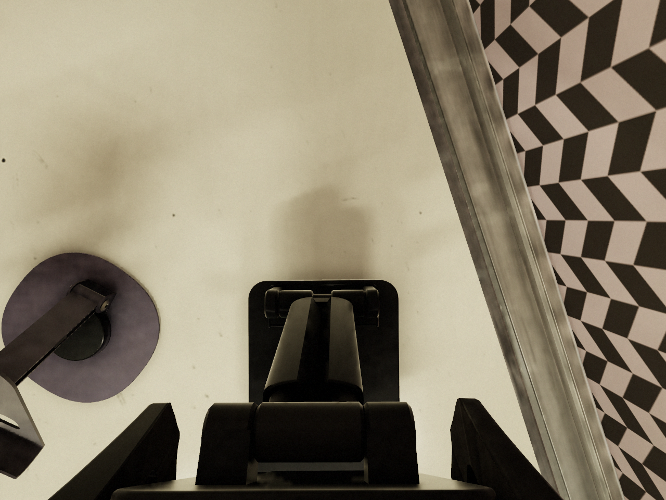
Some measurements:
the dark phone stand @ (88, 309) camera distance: 200 mm
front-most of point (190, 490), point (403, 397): point (190, 490)
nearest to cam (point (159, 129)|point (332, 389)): point (332, 389)
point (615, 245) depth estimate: 213 mm
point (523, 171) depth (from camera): 273 mm
